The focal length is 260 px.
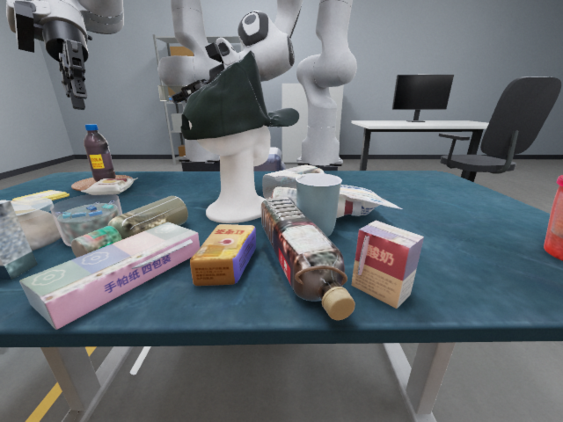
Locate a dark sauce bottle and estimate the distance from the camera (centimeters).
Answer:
(284,219), 40.3 centimeters

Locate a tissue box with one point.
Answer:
[60, 306]

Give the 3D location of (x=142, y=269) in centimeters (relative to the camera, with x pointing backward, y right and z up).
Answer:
(-35.5, -18.9, -7.9)

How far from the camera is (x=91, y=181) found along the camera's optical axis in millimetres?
799

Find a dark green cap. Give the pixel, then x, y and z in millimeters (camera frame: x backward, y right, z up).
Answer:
(210,107), at (-476, -129, 188)

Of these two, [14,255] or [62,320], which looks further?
[14,255]

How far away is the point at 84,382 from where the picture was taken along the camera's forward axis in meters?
0.850

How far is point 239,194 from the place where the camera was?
0.558m

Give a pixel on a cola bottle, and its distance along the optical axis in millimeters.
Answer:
(105, 168), 768 millimeters

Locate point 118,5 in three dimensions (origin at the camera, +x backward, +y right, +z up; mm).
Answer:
(-623, -388, 489)

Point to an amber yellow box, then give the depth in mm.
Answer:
(212, 261), 338 mm

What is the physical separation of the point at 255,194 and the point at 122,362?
3.152ft

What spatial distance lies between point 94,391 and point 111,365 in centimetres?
11.3

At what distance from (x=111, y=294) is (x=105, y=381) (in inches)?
35.61

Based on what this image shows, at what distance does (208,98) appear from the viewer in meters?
0.480

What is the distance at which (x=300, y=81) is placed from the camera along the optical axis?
100.5cm

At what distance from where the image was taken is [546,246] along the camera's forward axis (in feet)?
1.413

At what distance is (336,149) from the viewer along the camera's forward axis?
1.028 m

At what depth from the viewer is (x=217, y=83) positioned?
0.498 meters

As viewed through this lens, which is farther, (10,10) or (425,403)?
(425,403)

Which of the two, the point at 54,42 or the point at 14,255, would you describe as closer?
the point at 14,255

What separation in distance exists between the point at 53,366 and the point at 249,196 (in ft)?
2.642
